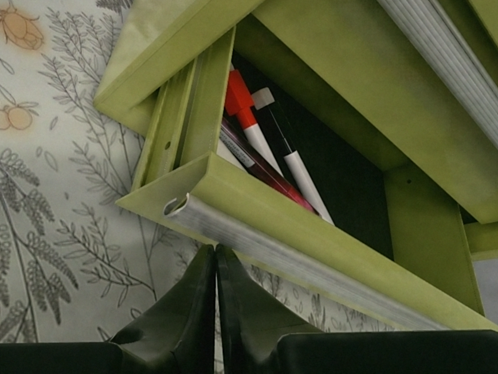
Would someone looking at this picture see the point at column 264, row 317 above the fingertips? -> No
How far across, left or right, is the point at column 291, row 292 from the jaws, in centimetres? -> 5.0 centimetres to the right
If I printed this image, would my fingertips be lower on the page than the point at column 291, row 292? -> No
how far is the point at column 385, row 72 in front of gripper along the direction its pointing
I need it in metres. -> 0.063 metres
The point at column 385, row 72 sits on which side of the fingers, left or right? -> Right
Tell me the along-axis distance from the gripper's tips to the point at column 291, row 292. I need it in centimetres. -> 3.1 centimetres
